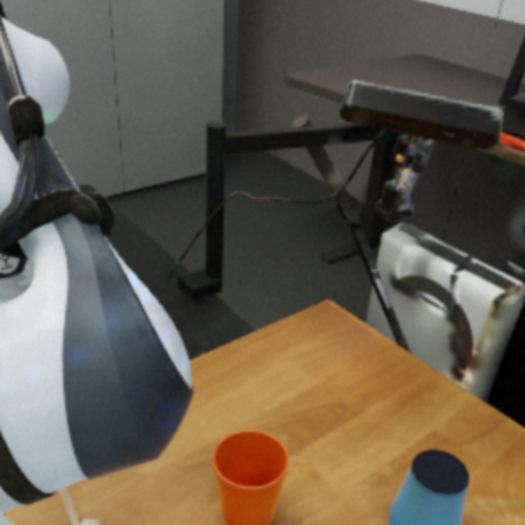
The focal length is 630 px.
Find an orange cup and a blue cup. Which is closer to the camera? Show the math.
Orange cup: pixel (249, 476), depth ≈ 70.2 cm
Blue cup: pixel (437, 501), depth ≈ 62.4 cm
Comparison: 62.4 < 70.2
Closer to the camera: blue cup
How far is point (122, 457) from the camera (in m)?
0.288
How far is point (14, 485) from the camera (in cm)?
27.9
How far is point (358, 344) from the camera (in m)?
0.945
